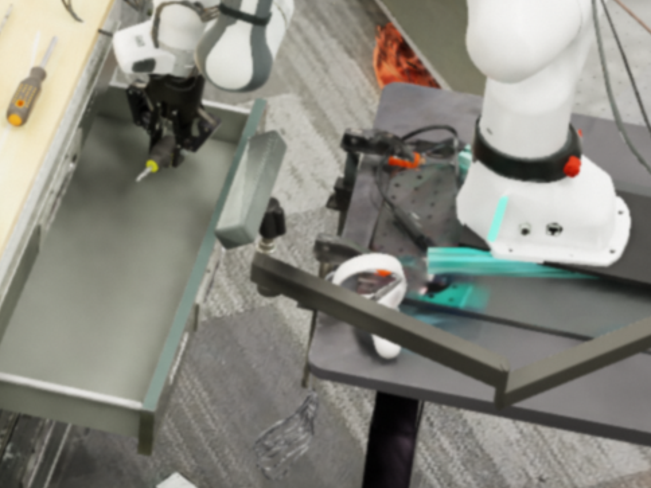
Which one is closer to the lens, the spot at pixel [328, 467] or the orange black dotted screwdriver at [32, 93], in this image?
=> orange black dotted screwdriver at [32, 93]
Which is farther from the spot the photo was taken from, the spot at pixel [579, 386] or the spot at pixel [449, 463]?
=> spot at pixel [449, 463]
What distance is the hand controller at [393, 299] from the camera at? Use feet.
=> 13.6
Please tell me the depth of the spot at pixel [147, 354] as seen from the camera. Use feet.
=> 14.2
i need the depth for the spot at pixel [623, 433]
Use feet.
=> 13.5
